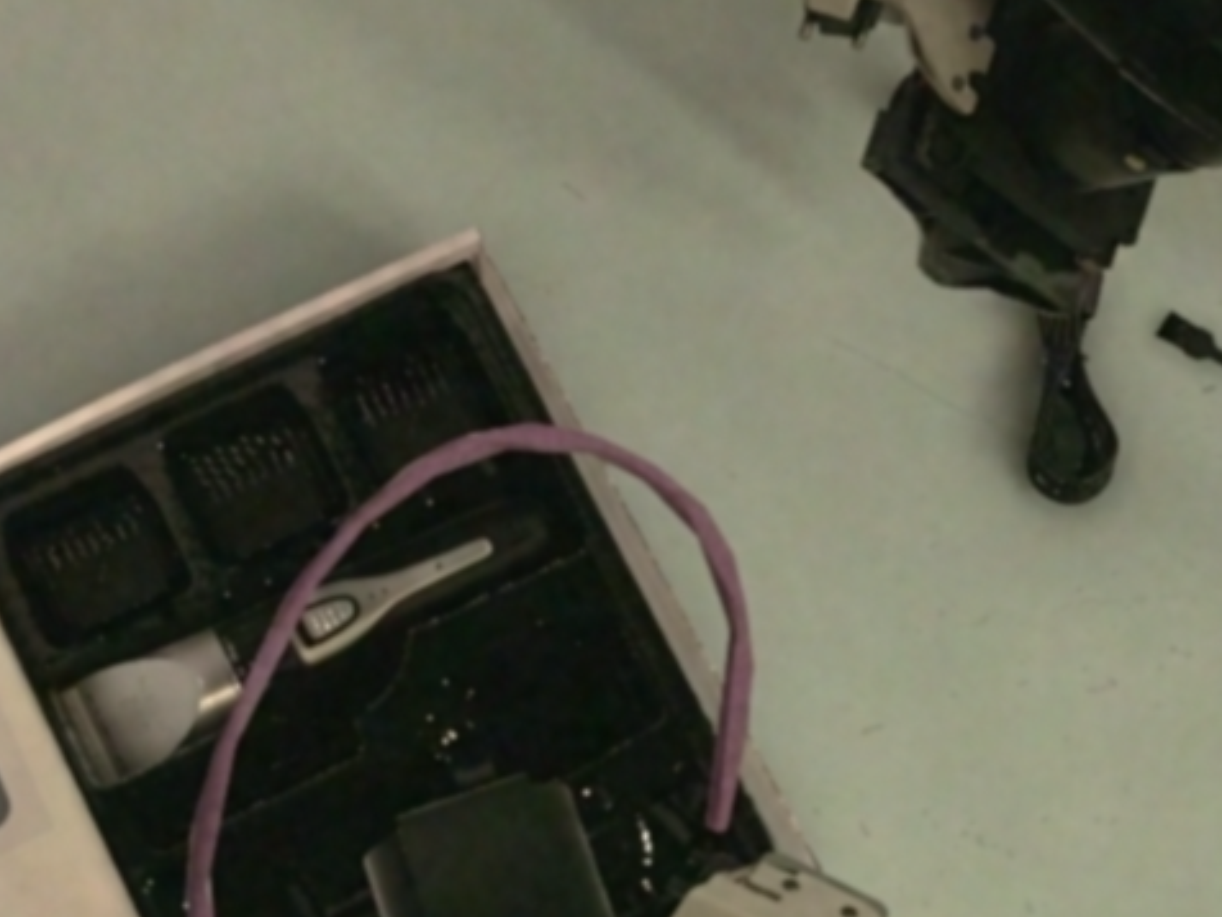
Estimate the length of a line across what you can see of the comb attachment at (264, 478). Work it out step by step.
Physical span ≈ 4.6 cm
Edges: (195, 514), (314, 454)
Span in the image = √((314 - 195)² + (514 - 454)²) = 133 px
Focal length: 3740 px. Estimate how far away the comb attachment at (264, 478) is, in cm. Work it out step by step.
Distance = focal length × physical span / span in the image = 3740 × 4.6 / 133 = 129.4 cm
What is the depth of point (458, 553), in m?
1.30
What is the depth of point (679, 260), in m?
1.39
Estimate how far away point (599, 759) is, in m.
1.27
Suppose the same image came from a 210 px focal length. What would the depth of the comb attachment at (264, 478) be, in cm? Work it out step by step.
Distance = focal length × physical span / span in the image = 210 × 4.6 / 133 = 7.3 cm
